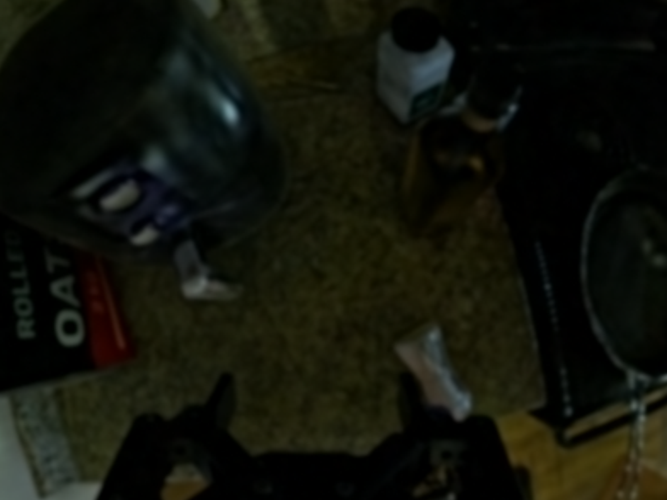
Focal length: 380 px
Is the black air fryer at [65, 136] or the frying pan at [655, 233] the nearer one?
The black air fryer.

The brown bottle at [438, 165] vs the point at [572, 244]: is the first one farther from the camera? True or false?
False.

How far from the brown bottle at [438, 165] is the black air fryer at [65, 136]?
28.5 cm.

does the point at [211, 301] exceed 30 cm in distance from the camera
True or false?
True.

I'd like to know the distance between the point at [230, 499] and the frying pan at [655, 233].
62.0 cm.

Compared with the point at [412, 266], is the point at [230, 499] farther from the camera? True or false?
False.

